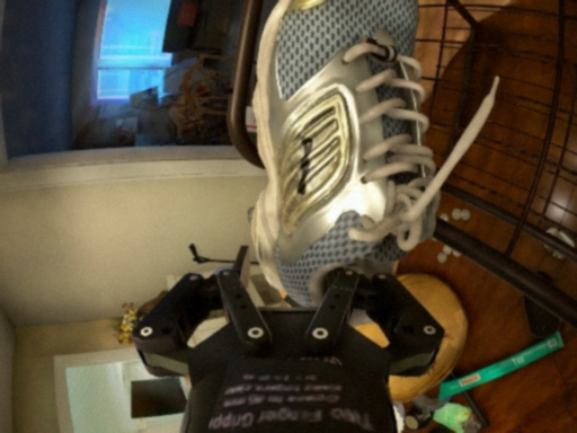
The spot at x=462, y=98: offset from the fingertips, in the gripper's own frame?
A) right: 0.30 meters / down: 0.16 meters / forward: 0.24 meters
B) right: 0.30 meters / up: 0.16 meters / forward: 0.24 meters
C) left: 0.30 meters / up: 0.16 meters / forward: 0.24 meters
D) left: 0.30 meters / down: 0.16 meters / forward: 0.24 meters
B
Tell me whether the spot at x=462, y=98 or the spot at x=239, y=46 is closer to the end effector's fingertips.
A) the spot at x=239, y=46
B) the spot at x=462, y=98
A
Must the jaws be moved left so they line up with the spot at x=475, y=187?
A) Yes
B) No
B
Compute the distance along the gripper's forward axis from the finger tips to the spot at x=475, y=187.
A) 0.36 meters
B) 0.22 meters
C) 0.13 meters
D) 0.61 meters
B
